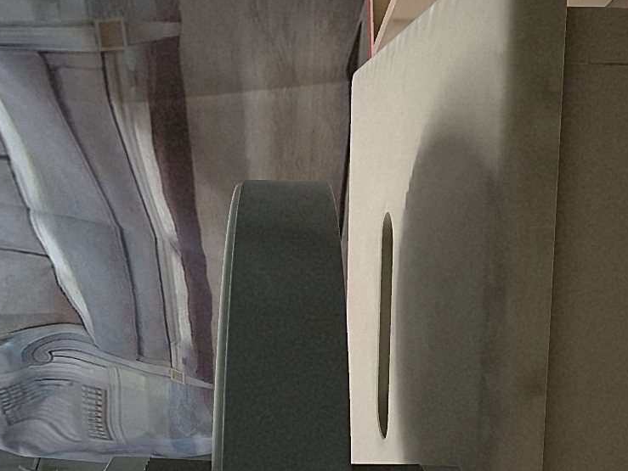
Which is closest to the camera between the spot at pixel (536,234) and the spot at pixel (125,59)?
spot at pixel (536,234)
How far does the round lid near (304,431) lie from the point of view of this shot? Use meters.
0.074
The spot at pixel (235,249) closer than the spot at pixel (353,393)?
Yep
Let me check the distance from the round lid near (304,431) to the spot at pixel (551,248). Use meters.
0.044
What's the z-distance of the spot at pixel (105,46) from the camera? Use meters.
0.541
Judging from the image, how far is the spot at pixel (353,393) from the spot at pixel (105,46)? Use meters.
0.432
